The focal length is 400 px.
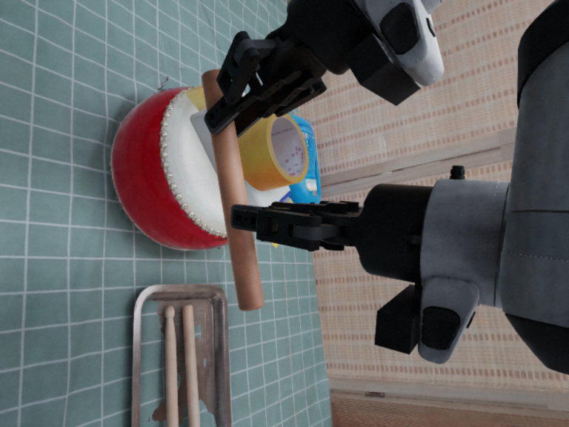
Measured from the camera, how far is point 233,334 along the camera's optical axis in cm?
70.3

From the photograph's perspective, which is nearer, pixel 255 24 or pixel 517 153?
pixel 517 153

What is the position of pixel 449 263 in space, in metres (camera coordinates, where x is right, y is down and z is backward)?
(0.107, 0.032, -0.258)

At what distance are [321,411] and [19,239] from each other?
28.22 inches

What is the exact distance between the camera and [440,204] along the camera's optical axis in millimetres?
266

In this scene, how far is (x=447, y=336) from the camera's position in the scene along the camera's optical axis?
27.1 cm

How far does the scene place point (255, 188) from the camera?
1.714 feet

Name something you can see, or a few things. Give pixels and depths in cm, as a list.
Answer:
- brown wooden rolling pin [235, 239]: 39.0 cm
- drumstick [169, 379]: 55.2 cm

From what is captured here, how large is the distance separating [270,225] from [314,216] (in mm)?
47

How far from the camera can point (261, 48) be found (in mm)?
313

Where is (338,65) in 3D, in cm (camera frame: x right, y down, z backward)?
(4.4, -12.2, -32.8)

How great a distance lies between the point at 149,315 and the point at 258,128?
12.03 inches

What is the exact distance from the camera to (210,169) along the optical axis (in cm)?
53.1

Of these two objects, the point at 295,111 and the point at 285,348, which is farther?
the point at 295,111

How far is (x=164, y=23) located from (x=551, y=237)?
70.1cm

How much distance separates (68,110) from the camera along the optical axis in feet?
1.676

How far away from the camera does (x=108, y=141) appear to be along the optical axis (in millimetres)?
552

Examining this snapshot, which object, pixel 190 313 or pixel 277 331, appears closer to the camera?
pixel 190 313
